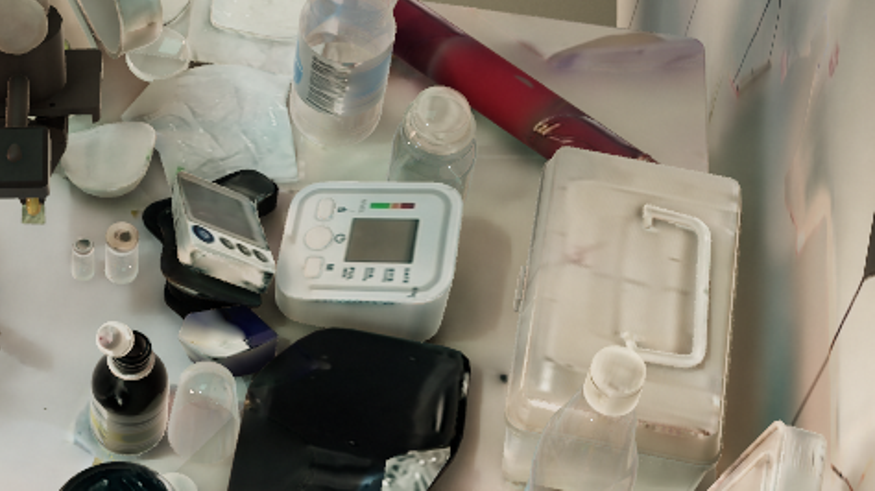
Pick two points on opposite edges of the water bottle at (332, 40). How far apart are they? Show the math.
Real span ≈ 6.8 cm
Endpoints: (297, 35), (392, 49)
Span in the image = √((392 - 297)² + (49 - 35)²) = 96 px
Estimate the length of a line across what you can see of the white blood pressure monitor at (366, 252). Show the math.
Real span ≈ 12.6 cm
Endpoints: (282, 241), (455, 265)
Span in the image = √((455 - 282)² + (265 - 241)²) = 175 px
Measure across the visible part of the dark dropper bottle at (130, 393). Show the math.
Real span ≈ 5.1 cm
Endpoints: (90, 393), (169, 393)
Span in the image = 169 - 90 = 79 px
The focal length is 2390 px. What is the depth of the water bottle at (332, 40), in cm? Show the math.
Depth = focal length · real span / span in the image = 2390 · 6.8 / 96 = 169.3 cm
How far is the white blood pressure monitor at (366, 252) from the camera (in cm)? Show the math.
Depth = focal length · real span / span in the image = 2390 · 12.6 / 175 = 172.1 cm
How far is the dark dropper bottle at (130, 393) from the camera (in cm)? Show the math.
Depth = focal length · real span / span in the image = 2390 · 5.1 / 79 = 154.3 cm
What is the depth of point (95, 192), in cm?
170.2
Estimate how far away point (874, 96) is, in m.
1.559
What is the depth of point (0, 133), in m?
1.494
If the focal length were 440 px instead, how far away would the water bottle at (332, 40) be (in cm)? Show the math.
Depth = focal length · real span / span in the image = 440 · 6.8 / 96 = 31.2 cm
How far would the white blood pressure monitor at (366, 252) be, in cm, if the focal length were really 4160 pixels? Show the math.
Depth = focal length · real span / span in the image = 4160 · 12.6 / 175 = 299.5 cm
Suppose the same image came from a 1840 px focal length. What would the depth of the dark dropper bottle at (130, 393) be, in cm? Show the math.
Depth = focal length · real span / span in the image = 1840 · 5.1 / 79 = 118.8 cm
